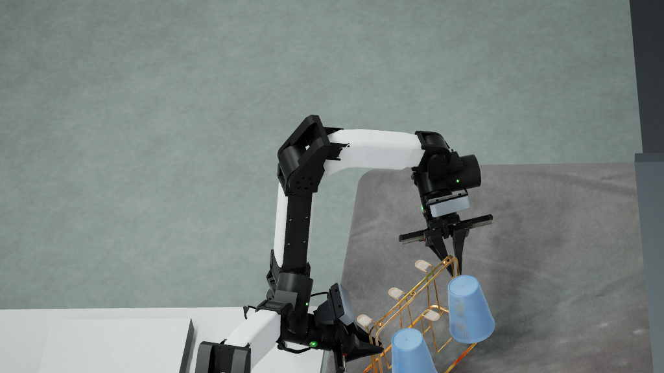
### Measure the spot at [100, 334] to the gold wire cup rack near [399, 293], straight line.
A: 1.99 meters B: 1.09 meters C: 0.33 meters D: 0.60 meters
D

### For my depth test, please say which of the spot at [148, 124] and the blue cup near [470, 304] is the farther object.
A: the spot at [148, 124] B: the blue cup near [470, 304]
A

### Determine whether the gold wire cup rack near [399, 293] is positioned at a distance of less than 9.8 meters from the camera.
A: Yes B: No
A

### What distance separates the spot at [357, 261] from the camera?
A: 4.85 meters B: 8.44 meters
A

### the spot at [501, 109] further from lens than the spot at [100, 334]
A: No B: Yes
B

